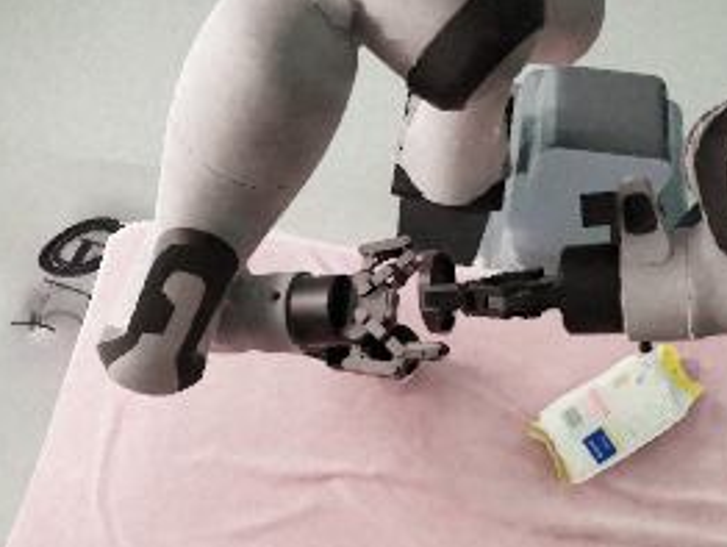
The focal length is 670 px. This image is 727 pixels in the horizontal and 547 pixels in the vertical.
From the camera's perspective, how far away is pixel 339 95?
425 millimetres

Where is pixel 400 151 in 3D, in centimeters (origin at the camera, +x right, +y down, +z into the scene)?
(6.3, -18.5, 104.1)

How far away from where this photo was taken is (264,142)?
0.433 m

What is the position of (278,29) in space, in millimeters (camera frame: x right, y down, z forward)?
(-46, -138, 395)

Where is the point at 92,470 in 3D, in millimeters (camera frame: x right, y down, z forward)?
(-341, 254, 879)

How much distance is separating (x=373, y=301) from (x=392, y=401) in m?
0.267

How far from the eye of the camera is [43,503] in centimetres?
86.4

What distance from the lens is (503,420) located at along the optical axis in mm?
894

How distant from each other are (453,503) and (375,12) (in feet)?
2.112

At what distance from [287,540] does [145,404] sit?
0.260m

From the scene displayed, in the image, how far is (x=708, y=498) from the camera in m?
0.845

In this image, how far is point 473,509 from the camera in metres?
0.848

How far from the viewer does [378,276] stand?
687 mm

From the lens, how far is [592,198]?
0.491 m

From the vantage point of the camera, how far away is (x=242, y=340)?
729mm
